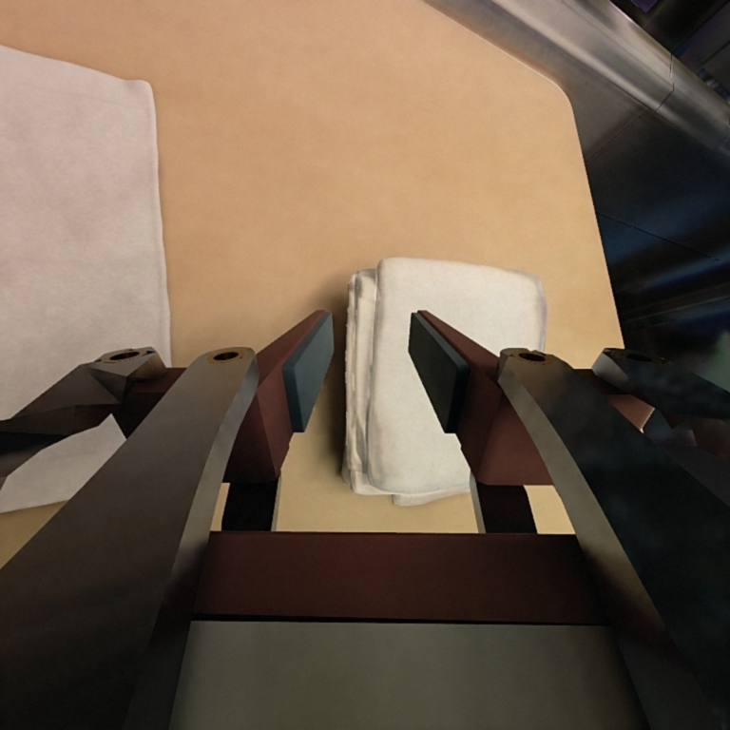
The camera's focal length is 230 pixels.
Q: Which is nearer to the camera, would you say: point (12, 28) or point (668, 580)?
A: Closer: point (668, 580)
Q: From where this photo was taken, how far away is the folded white towel located at (357, 478)?
A: Maybe 144 millimeters.
Q: hey which is further back, point (313, 74) or point (232, 289)
A: Point (313, 74) is farther.
Q: Depth reading at point (584, 527)?
A: I'd estimate 17 millimeters.
